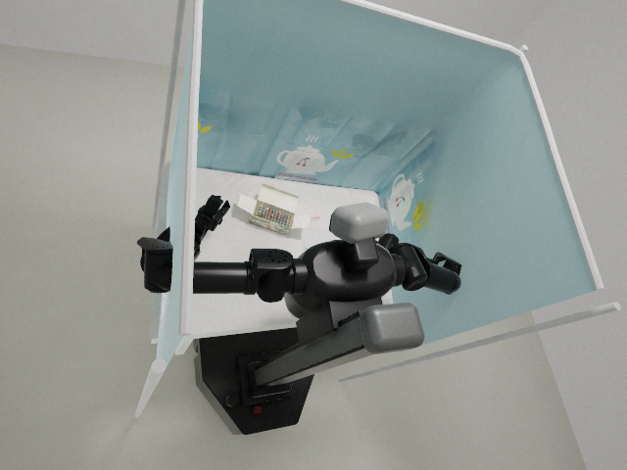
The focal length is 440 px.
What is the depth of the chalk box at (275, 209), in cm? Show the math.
Actual span ≈ 30.7 cm
Edges: (240, 197), (309, 221)
Span in pixels = sqrt((309 - 240)^2 + (221 - 197)^2) = 73 px
Distance from the camera = focal length * actual span / span in pixels = 440 * 30.7 / 73 = 185.0 cm
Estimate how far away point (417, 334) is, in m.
1.074
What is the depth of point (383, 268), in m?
1.299
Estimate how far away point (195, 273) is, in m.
1.125
